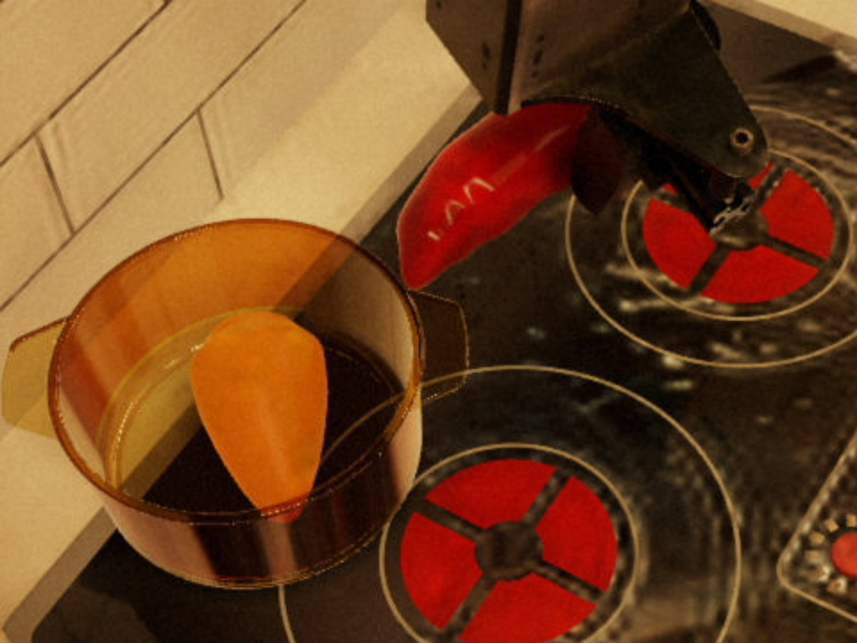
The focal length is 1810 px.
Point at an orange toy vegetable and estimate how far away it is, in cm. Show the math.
Location: (276, 375)
Edges: (205, 426), (327, 386)
Size in the image = sqrt((327 - 205)^2 + (426 - 386)^2) = 128 px
Real size ≈ 3.0 cm
Distance = focal length * real size / size in the image = 1810 * 3.0 / 128 = 42.4 cm
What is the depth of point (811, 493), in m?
0.43
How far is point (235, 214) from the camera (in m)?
0.50
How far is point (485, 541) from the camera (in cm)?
42.8
